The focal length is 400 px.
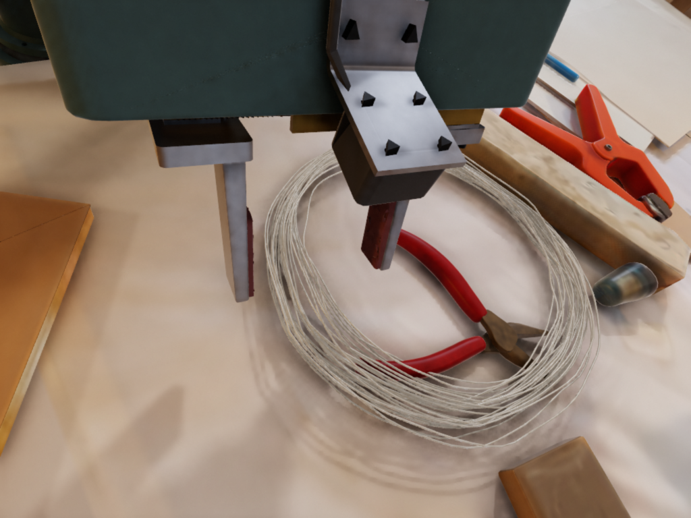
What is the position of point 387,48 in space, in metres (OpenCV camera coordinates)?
(0.011, -0.057, 0.109)

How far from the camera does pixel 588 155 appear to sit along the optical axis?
33.5cm

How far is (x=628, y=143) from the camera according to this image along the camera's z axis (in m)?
0.391

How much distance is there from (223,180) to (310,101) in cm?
4.0

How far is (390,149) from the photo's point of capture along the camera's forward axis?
0.095m

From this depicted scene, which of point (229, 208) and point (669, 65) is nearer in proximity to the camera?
point (229, 208)

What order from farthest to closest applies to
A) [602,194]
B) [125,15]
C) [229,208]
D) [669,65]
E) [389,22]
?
[669,65] > [602,194] > [229,208] > [389,22] > [125,15]

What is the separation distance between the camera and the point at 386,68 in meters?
0.112

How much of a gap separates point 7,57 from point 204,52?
67.5cm

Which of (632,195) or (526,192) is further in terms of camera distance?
(632,195)

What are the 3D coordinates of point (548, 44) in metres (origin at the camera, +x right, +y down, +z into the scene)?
(0.069, -0.073, 0.137)

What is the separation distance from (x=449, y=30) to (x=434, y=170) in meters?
0.046

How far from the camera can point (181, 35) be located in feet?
0.294

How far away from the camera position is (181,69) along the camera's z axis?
9.4cm

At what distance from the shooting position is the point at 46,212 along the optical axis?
0.193 metres

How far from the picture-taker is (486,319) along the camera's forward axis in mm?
232

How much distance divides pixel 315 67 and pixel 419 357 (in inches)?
5.99
